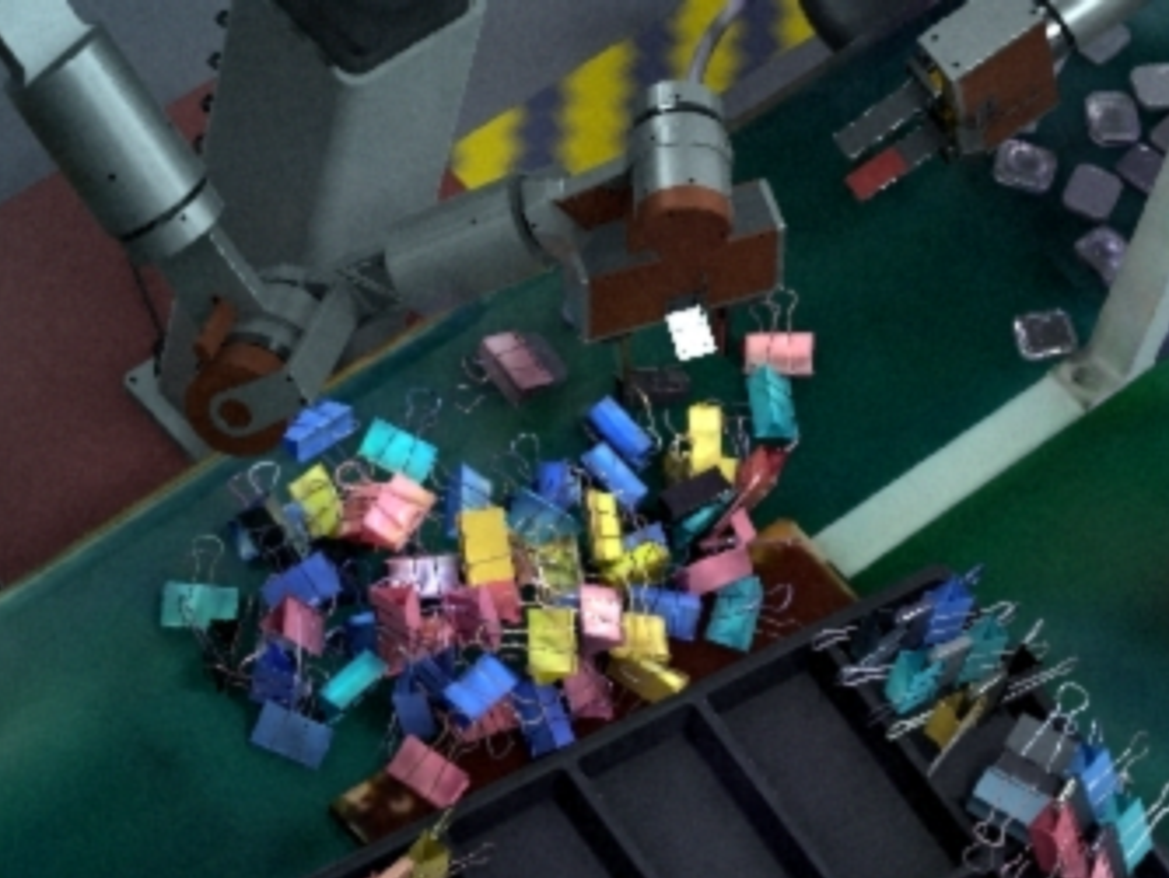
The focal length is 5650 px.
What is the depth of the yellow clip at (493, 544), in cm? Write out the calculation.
Physical size ≈ 5.3 cm
Edge pixels: (487, 507), (499, 580)
Size in pixels = √((499 − 487)² + (580 − 507)²) = 74 px
Distance = focal length × physical size ÷ size in pixels = 5650 × 5.3 ÷ 74 = 404.7 cm
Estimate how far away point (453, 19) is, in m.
4.241
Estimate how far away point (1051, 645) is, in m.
4.217
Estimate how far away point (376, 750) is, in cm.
404.1
